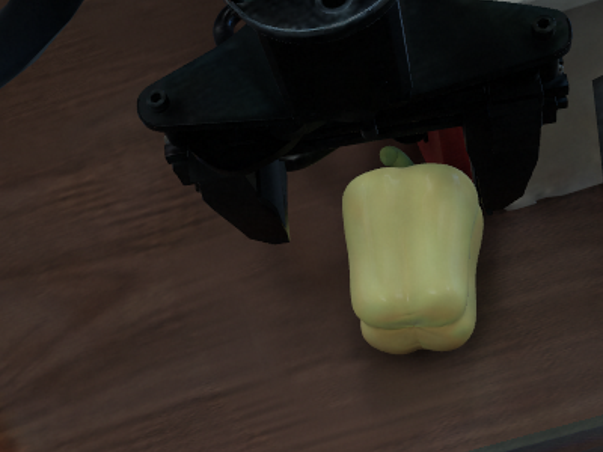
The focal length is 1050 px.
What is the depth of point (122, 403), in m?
0.37
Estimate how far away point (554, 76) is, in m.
0.25
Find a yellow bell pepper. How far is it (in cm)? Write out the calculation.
Position in the image: (410, 220)
Edge pixels: (413, 161), (413, 352)
Span in the image = 352 - 161 = 191 px
True span ≈ 6.3 cm
Distance from the camera = focal length × true span / span in the image = 1050 × 6.3 / 191 = 34.6 cm
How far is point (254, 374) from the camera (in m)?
0.36
